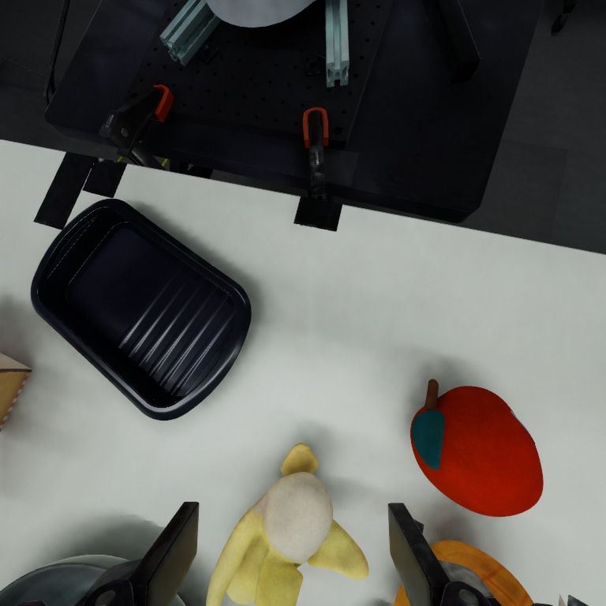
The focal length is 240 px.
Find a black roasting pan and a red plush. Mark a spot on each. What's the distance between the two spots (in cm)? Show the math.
Black roasting pan: at (170, 292), depth: about 27.6 cm
Red plush: at (489, 455), depth: about 14.6 cm
Offset in the image plane: about 28.6 cm
Depth offset = 27.6 - 14.6 = 13.0 cm
Straight-line distance = sqrt(offset in the image plane^2 + depth offset^2) = sqrt(28.6^2 + 13.0^2) = 31.4 cm
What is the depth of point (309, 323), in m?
0.254
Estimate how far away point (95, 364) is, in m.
0.243
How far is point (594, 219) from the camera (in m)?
0.955
